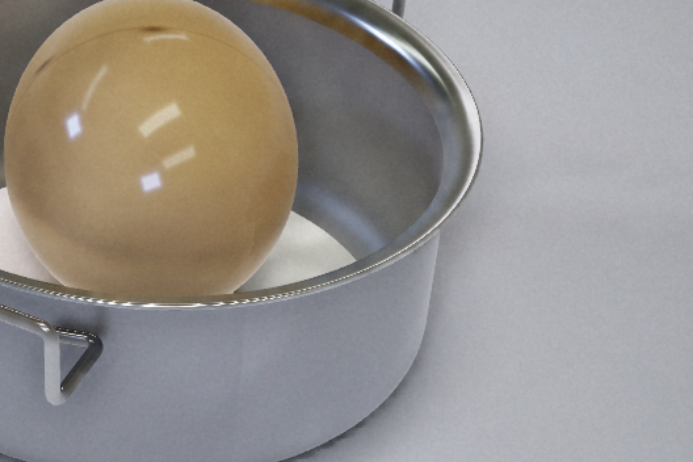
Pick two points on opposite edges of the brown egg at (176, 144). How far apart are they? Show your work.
True size ≈ 4.4 cm
Edge pixels: (4, 144), (297, 144)
Apparent size = 297 - 4 = 293 px
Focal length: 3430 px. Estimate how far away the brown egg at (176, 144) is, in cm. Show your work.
Distance from the camera = focal length * true size / apparent size = 3430 * 4.4 / 293 = 51.5 cm
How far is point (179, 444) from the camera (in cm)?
49.4
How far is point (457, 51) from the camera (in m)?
0.607
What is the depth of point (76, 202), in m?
0.503
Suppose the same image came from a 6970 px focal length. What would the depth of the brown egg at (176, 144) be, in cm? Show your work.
Distance from the camera = focal length * true size / apparent size = 6970 * 4.4 / 293 = 104.7 cm
